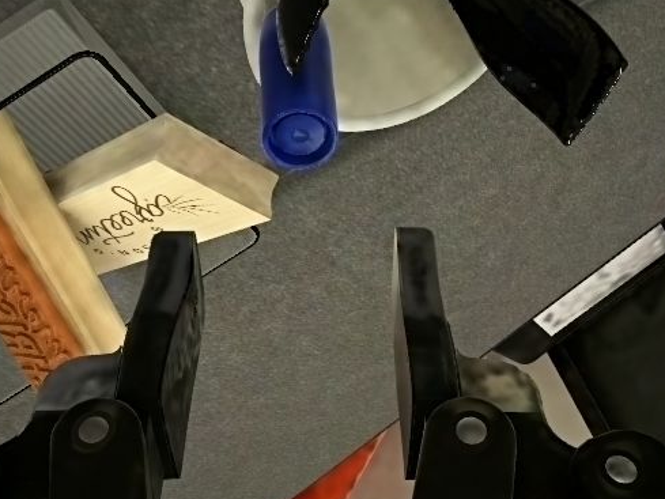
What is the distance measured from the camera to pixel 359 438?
680mm

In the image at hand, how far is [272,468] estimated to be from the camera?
657 mm

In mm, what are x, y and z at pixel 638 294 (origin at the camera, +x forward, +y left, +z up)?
(1310, -471, -69)

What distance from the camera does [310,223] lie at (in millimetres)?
466

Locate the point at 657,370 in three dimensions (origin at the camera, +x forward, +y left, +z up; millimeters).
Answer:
(1248, -474, -176)

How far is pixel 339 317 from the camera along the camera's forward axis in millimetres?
543

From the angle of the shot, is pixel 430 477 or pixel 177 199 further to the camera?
pixel 177 199

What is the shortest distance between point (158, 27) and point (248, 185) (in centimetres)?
9.1

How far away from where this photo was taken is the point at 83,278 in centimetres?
31.9

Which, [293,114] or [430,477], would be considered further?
[293,114]

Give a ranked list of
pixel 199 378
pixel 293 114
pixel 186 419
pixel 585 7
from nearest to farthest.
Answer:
pixel 186 419, pixel 293 114, pixel 585 7, pixel 199 378

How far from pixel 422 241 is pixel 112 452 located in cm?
6.2

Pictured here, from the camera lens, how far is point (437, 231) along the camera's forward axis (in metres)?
0.519

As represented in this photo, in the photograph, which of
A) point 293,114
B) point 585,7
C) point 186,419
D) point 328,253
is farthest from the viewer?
point 328,253

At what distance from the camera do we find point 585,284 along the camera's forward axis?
4.035 ft

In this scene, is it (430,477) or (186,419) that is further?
(186,419)

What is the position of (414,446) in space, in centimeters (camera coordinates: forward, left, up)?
(12.9, -1.2, -2.9)

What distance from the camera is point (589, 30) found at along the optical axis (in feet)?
0.662

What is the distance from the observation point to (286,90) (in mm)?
179

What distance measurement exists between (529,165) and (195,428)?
0.911 ft

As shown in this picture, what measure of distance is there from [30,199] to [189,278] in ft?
0.605

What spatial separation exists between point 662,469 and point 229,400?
1.547ft

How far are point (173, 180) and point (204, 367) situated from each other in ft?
0.873
